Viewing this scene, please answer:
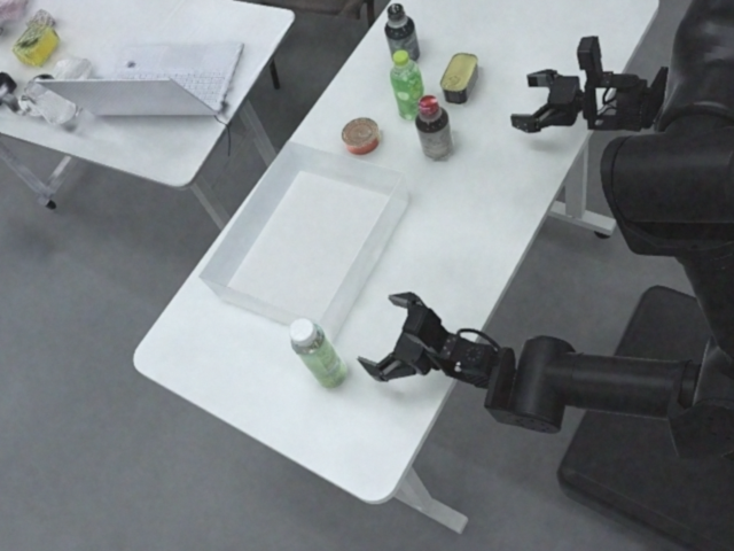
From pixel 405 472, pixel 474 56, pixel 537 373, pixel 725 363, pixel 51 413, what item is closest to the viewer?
pixel 725 363

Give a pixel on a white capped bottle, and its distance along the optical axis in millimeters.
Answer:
(322, 369), 1177 millimeters

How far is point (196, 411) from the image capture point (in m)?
2.178

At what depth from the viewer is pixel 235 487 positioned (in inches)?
80.07

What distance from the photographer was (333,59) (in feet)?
9.185

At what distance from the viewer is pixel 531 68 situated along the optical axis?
1.515 metres

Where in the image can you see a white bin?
(289,256)

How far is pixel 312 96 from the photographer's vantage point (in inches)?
107.21

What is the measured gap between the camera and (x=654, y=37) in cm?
250.2

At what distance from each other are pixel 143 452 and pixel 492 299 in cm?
133.2

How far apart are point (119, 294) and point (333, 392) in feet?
4.745

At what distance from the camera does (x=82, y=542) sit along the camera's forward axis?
2053 mm

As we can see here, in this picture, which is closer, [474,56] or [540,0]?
[474,56]

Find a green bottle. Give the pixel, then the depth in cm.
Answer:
(405,88), 143.4 cm

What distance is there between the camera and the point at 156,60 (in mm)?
1948

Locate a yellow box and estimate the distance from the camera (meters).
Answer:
(30,51), 2.025 meters

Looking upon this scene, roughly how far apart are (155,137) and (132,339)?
2.639 feet

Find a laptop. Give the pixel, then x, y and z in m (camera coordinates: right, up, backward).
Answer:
(193, 69), at (-0.452, 0.536, -1.896)

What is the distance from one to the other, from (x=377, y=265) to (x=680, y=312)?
859 millimetres

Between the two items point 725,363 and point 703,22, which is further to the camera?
point 725,363

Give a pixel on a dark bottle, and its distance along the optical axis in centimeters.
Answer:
(435, 140), 139.4 centimeters

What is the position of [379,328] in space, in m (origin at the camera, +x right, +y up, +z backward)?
(0.021, -0.095, -1.291)

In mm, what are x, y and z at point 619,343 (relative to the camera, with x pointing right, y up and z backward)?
(619, -167, -1782)
